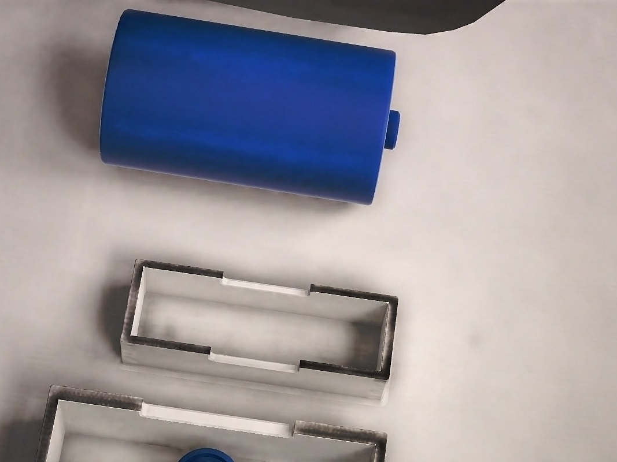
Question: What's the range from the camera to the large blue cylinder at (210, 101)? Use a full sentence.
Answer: The depth of the large blue cylinder at (210, 101) is 352 millimetres.

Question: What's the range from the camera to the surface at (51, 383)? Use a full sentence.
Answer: The depth of the surface at (51, 383) is 358 millimetres.

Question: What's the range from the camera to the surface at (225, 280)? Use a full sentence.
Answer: The depth of the surface at (225, 280) is 359 millimetres.

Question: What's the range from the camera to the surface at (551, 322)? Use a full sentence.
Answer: The depth of the surface at (551, 322) is 371 millimetres.

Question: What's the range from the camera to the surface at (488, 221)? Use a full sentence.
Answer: The depth of the surface at (488, 221) is 380 millimetres.

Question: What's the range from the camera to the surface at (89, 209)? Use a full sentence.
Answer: The depth of the surface at (89, 209) is 375 millimetres.

